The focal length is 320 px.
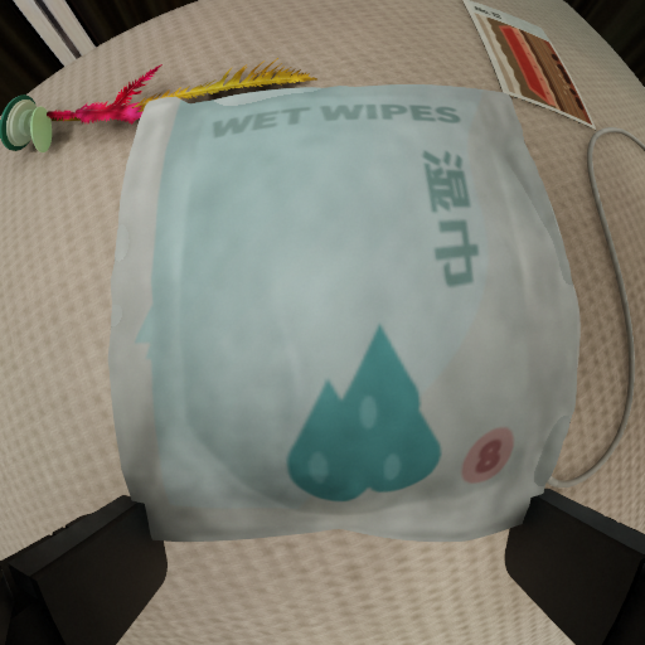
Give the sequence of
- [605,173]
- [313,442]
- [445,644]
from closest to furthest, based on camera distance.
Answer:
[313,442] < [445,644] < [605,173]

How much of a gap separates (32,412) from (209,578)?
5.07 inches

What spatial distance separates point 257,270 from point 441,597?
18.0cm

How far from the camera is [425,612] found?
0.376 ft

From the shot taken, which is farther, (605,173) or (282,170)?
(605,173)

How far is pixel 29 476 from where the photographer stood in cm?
11.6

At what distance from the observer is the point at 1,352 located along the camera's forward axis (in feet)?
0.404

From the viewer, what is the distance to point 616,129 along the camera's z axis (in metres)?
0.143

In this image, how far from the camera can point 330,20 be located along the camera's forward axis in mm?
149

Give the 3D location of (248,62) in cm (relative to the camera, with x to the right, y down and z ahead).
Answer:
(-4.3, -15.3, 14.3)

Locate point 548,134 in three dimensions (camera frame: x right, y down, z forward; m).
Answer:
(0.142, -0.119, 0.143)

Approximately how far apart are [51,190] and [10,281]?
0.196 feet

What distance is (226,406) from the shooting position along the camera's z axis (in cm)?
4.8

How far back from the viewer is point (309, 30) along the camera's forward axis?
14.7 cm

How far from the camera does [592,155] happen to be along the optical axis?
143 millimetres

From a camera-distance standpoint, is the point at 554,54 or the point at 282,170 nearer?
the point at 282,170

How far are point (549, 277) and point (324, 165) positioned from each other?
0.046 meters
